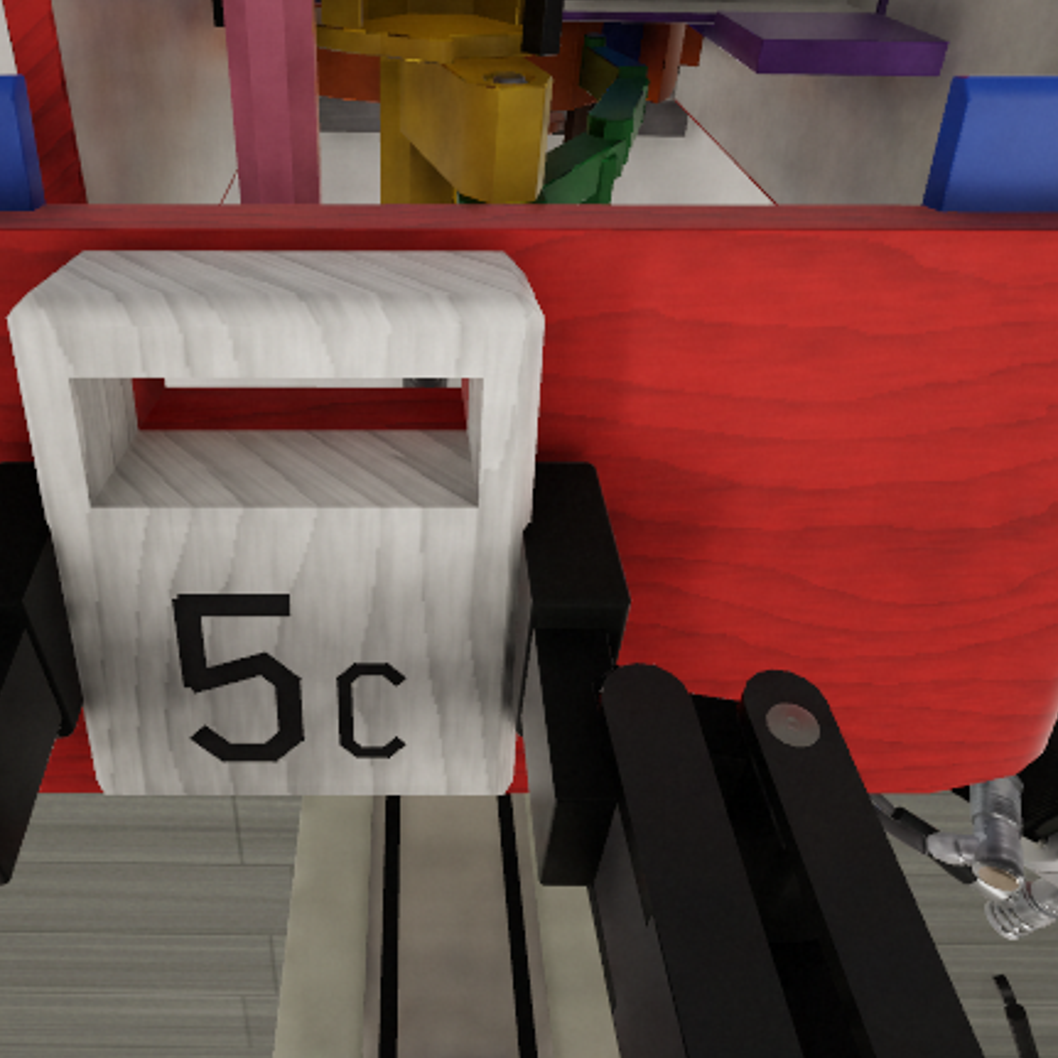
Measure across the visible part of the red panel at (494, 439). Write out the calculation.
True size ≈ 5.7 cm
Edges: (494, 794), (495, 203)
Apparent size = √((495 - 494)² + (794 - 203)²) = 591 px
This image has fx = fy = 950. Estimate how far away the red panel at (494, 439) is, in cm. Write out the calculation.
Distance from the camera = focal length × true size / apparent size = 950 × 5.7 / 591 = 9.2 cm
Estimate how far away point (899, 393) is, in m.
0.09
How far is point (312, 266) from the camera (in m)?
0.08
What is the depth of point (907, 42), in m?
0.16
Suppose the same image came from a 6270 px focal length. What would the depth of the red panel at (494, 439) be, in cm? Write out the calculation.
Distance from the camera = focal length × true size / apparent size = 6270 × 5.7 / 591 = 60.5 cm
